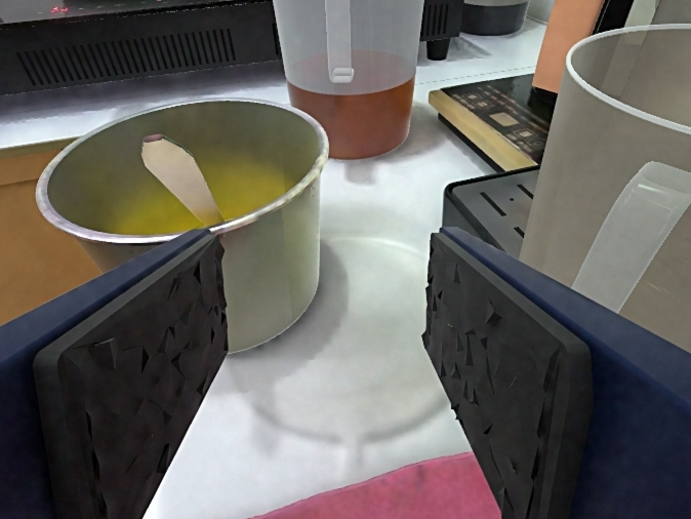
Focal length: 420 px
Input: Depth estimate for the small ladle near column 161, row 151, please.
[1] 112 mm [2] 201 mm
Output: [1]
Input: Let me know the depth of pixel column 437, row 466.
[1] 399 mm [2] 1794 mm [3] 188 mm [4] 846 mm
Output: [3]
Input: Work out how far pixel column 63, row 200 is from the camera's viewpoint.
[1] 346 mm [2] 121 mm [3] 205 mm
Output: [3]
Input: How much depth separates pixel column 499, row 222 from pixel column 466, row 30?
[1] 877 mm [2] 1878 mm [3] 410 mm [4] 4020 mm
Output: [3]
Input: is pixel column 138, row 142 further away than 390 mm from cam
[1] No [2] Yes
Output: [1]
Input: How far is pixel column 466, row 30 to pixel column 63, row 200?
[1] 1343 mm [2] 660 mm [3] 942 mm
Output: [2]
